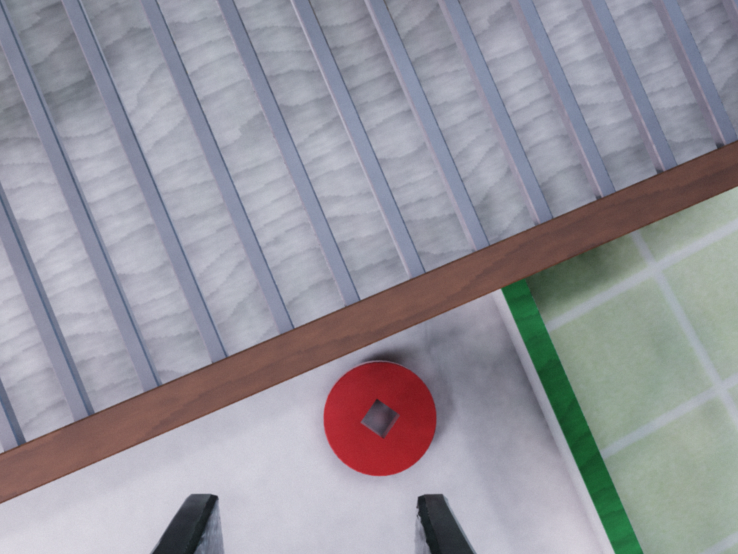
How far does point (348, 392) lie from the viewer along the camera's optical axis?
0.601 ft

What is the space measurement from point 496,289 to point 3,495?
9.4 cm

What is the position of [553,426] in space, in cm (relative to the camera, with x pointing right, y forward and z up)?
(4.6, 17.3, -3.7)

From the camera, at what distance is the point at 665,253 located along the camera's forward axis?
20.4 centimetres

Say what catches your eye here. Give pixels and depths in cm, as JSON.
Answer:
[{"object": "red coin", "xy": [364, 442], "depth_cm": 18.3}]

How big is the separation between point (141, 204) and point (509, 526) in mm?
127

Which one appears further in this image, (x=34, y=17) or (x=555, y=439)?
(x=555, y=439)

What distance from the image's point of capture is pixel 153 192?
0.408ft

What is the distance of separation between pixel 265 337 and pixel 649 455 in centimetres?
12.0

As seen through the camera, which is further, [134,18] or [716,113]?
[134,18]

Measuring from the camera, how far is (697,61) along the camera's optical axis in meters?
0.133

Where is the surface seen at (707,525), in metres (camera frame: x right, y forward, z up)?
(0.097, 0.201, -0.071)

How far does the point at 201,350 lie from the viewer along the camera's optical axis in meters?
0.155

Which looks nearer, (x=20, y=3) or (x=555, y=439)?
(x=20, y=3)

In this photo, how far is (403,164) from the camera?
0.526ft

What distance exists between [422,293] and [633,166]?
0.233ft

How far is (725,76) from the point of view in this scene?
0.547 ft

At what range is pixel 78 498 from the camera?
0.598ft
